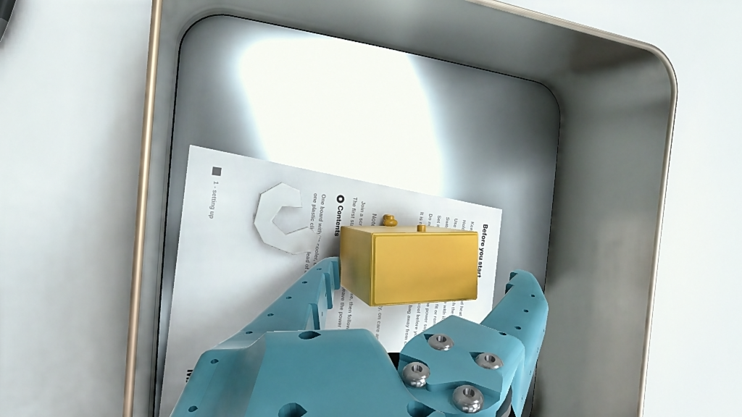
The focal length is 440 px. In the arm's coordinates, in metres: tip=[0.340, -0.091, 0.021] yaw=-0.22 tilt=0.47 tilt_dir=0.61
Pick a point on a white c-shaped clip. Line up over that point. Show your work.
White c-shaped clip: at (277, 196)
Going straight down, the gripper lands at: (369, 255)
Gap right in the picture: about -0.036 m
Gap up in the picture: about 0.025 m
Picture right, in the arm's axes = (cos(yaw), sin(yaw)) = (cos(-0.22), sin(-0.22)) = (0.976, -0.218)
Picture up, in the arm's axes = (-sin(yaw), cos(yaw)) = (0.218, 0.976)
Move = gap right * picture right + gap up * picture up = -0.036 * (0.976, -0.218) + 0.025 * (0.218, 0.976) = (-0.030, 0.032) m
Target = tip + move = (0.340, -0.091) + (-0.030, 0.032) = (0.310, -0.059) m
Distance to move = sqrt((-0.030)^2 + 0.032^2) = 0.044 m
Lined up before moving (within 0.02 m)? 0.044 >= 0.02, so no
